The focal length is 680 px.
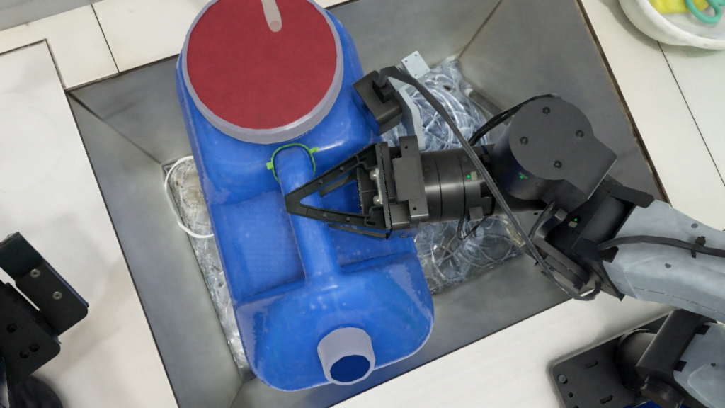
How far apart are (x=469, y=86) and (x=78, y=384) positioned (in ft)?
2.479

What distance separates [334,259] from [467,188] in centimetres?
11.4

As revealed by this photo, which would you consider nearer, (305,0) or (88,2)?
(305,0)

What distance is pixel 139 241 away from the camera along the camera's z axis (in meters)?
0.800

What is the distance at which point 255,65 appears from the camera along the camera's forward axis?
0.537m

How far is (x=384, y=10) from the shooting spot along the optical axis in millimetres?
852

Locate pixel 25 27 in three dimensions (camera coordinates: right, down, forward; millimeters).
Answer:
(-360, -189, 729)

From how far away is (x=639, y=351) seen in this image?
69.6cm

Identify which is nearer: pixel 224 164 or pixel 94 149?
pixel 224 164

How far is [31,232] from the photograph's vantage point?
0.701 m

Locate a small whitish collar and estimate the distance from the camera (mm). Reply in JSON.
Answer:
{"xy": [350, 346], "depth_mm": 511}

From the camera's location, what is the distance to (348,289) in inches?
20.14

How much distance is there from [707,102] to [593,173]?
474mm

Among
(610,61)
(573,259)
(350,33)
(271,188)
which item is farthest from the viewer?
(350,33)

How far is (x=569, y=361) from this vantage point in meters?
0.732

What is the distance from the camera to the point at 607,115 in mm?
847

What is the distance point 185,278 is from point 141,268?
7.91 inches

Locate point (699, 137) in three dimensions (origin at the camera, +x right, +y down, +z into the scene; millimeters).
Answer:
(401, -79, 813)

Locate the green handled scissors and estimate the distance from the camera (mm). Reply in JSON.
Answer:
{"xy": [715, 7], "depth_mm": 810}
